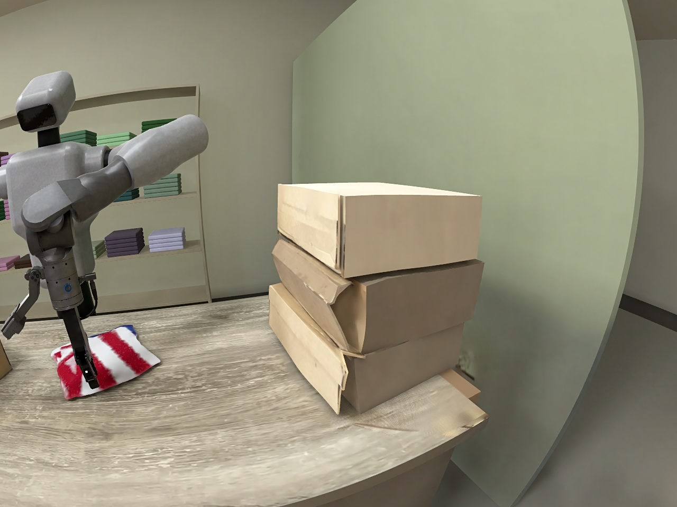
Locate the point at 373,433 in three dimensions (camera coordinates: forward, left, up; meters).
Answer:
(0.386, -0.049, -0.254)

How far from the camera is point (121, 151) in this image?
415 mm

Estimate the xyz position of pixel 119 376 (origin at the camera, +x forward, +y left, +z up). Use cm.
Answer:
(44.0, 40.0, -22.6)

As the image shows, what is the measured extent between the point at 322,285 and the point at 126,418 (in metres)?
0.382

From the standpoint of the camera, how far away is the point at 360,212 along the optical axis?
365 millimetres

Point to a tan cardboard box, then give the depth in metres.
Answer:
(347, 227), 0.363 metres

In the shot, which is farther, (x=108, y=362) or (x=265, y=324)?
(x=265, y=324)

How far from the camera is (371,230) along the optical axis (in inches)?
14.82

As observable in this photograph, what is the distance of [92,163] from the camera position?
0.589m

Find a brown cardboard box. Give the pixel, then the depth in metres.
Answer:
[439, 351], 0.496 metres

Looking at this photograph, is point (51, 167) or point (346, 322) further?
point (51, 167)

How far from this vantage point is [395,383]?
0.453m

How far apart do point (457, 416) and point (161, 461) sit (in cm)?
42.9

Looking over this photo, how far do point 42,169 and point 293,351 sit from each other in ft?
2.470

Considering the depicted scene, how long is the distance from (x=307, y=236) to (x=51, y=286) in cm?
41.1

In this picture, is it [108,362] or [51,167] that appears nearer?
[108,362]

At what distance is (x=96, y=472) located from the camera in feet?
0.813

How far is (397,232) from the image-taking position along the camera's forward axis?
0.391 m

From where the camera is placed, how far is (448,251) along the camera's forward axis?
0.436 metres
